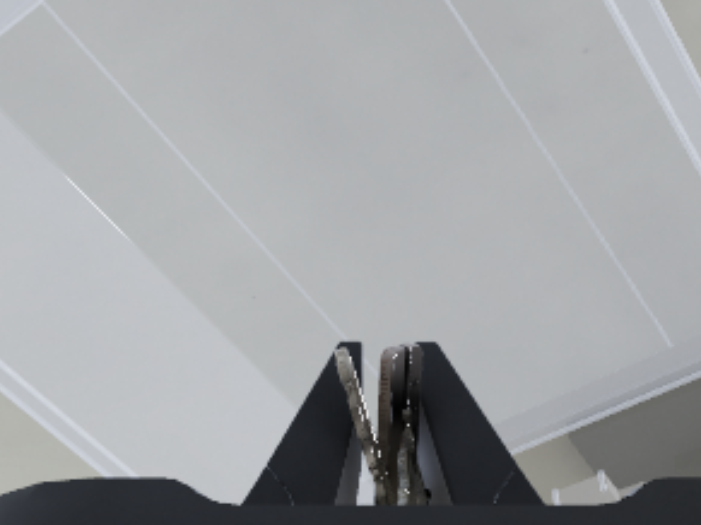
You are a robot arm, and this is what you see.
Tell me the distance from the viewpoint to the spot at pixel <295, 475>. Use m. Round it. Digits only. 0.11
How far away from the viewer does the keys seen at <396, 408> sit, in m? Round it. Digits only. 0.12
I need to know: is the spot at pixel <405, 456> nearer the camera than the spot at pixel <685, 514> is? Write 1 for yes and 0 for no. 0
